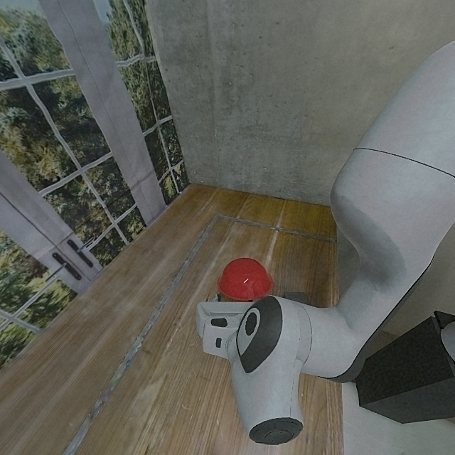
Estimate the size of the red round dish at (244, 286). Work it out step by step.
Actual size ≈ 15.7 cm
Opposite edges: (218, 279), (272, 279)
Size in the image = 272 − 218 = 54 px
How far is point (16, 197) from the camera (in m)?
0.422
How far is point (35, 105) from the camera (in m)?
0.424
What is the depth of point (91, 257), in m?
0.621
